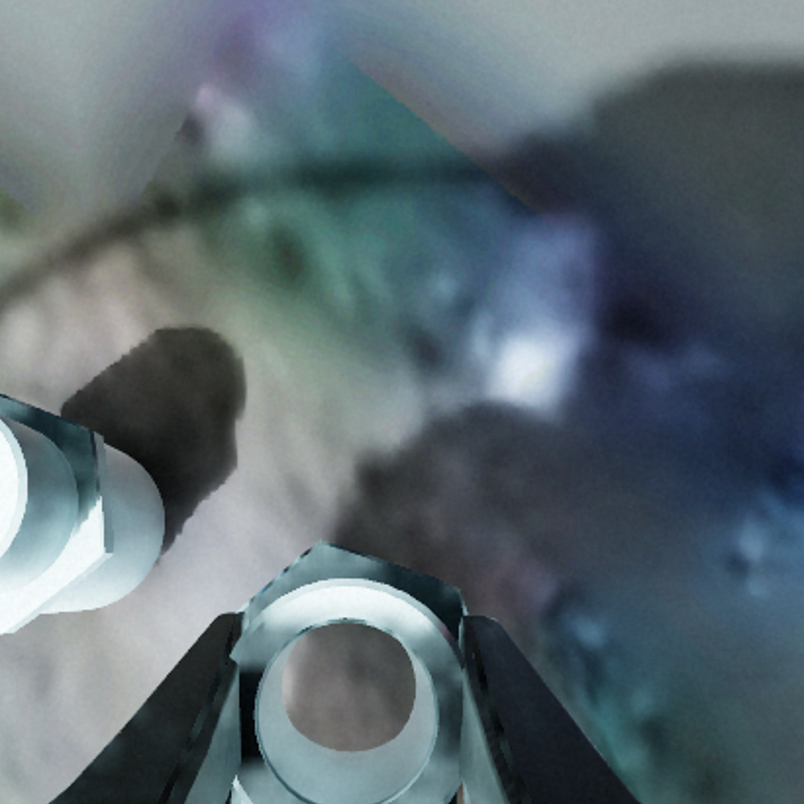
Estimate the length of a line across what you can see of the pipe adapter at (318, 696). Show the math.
Physical size: about 2.1 cm
Edge pixels: (239, 694), (462, 701)
Size in pixels = sqrt((462 - 239)^2 + (701 - 694)^2) = 223 px
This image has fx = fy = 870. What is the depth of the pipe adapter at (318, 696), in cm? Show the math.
Depth = focal length * physical size / size in pixels = 870 * 2.1 / 223 = 8.2 cm
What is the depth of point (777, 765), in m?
0.155
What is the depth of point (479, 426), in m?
0.170
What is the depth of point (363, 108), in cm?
18.6
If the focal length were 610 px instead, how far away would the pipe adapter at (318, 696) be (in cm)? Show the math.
Depth = focal length * physical size / size in pixels = 610 * 2.1 / 223 = 5.7 cm
